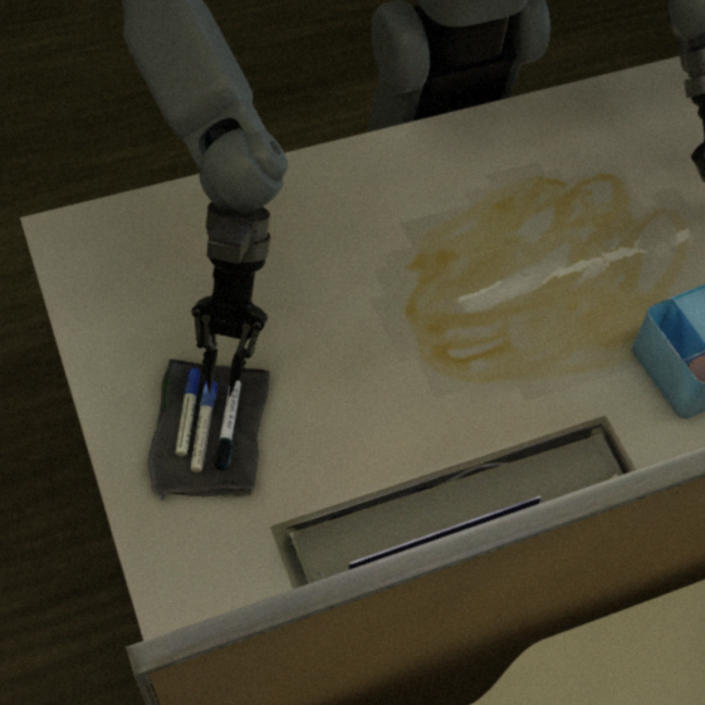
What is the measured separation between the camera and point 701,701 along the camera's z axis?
1454 millimetres

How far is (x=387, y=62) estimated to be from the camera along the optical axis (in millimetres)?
1926

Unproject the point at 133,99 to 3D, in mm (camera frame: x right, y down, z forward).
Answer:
(-558, -644, 3062)

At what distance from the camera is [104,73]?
3107 millimetres

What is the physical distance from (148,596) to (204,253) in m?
0.55

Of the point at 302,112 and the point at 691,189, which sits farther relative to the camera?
the point at 302,112

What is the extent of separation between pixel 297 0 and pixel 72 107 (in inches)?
27.72

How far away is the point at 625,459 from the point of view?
1626 millimetres

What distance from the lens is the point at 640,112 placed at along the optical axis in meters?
2.00

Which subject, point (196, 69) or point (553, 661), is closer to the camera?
point (196, 69)

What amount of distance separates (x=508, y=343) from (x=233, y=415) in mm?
419

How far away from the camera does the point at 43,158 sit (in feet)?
9.65

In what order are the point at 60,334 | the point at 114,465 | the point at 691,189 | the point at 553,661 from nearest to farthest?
the point at 553,661, the point at 114,465, the point at 60,334, the point at 691,189

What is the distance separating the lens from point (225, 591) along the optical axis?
4.917 ft

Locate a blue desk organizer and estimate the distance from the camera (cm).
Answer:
(679, 331), 167.1 cm

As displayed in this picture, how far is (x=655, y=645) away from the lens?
149.3 cm

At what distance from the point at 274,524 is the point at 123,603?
2.860 feet

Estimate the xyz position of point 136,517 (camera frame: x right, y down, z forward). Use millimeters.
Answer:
(-283, 216, 1550)
